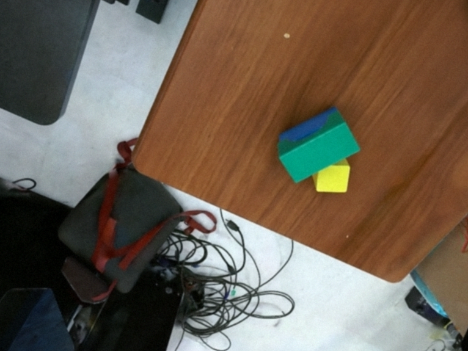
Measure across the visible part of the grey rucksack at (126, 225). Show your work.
Real size ≈ 39.4 cm
Opposite edges: (68, 282), (166, 187)
Apparent size = √((166 - 68)² + (282 - 187)²) = 136 px
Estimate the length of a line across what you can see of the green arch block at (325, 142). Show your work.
Real size ≈ 5.9 cm
Opposite edges: (284, 165), (349, 129)
Apparent size = √((349 - 284)² + (165 - 129)²) = 74 px
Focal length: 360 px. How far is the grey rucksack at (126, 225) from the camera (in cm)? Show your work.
Distance = focal length × real size / apparent size = 360 × 39.4 / 136 = 104.3 cm
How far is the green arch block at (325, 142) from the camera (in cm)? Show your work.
Distance = focal length × real size / apparent size = 360 × 5.9 / 74 = 28.7 cm
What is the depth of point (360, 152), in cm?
35.1
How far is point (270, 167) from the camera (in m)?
0.360
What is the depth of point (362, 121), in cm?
33.7
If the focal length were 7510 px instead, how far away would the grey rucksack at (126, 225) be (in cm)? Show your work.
Distance = focal length × real size / apparent size = 7510 × 39.4 / 136 = 2175.7 cm
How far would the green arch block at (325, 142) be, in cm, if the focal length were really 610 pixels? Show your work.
Distance = focal length × real size / apparent size = 610 × 5.9 / 74 = 48.6 cm
